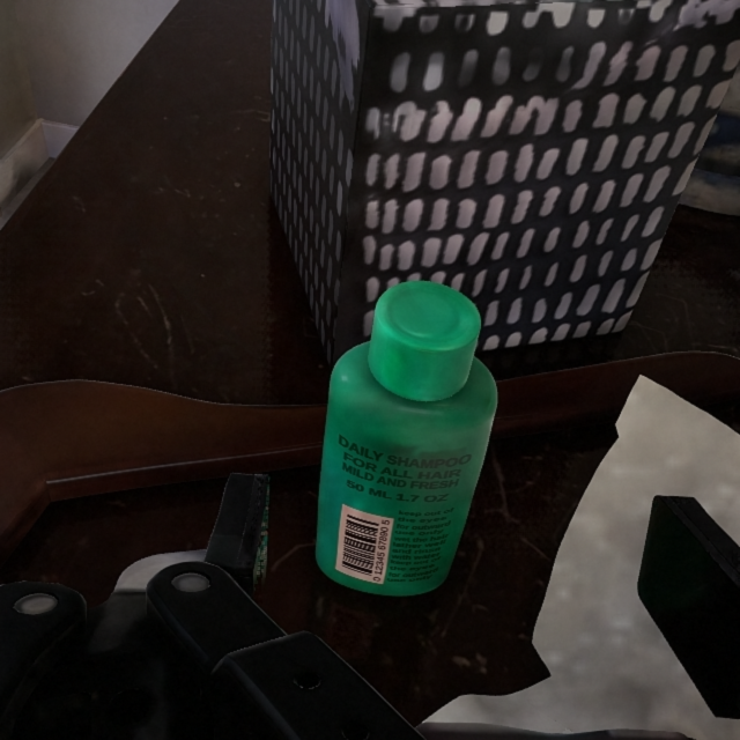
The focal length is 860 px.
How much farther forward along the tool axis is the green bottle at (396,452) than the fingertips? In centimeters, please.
Roughly 2.6 centimeters ahead of the tips.
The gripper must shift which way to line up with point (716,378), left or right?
My answer: right.
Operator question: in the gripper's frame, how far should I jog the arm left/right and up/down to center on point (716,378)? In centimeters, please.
To line the gripper up with point (716,378) in its own frame, it should move 10.9 centimeters right and 1.1 centimeters down.
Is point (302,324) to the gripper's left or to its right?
Left, judging by the image.
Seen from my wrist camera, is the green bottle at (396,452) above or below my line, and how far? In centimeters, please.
That's 0.3 centimeters up, gripper frame.
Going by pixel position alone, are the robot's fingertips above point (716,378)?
No.
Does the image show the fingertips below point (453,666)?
No.
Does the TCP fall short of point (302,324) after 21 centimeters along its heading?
No
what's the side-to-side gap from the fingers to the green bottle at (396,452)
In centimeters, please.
0.9 centimeters left to line up with the green bottle at (396,452).
